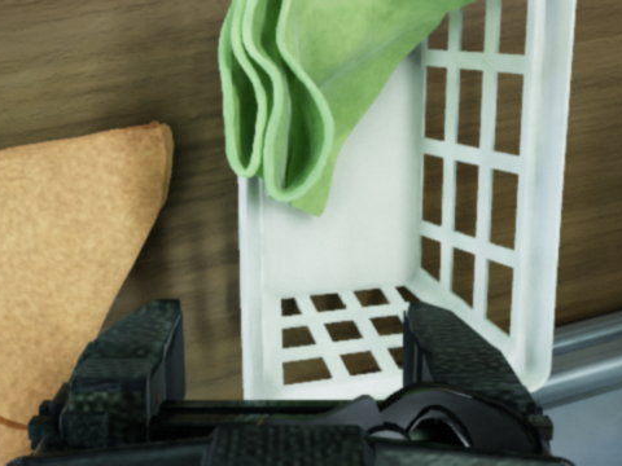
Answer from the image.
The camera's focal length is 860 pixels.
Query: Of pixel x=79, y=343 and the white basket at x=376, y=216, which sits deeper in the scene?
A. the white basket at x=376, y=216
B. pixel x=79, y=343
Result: A
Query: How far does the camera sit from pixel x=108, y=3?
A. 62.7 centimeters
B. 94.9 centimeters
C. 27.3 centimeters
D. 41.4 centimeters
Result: C
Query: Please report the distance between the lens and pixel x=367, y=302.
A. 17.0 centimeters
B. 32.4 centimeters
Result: B
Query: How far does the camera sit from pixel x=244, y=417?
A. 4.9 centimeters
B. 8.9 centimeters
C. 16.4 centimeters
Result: C
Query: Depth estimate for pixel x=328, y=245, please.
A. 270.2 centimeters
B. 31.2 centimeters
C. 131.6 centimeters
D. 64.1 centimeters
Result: B
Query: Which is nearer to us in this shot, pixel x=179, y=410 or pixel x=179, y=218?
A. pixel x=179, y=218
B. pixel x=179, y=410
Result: B
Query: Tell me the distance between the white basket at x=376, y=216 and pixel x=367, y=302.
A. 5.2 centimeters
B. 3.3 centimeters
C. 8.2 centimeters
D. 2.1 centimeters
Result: B
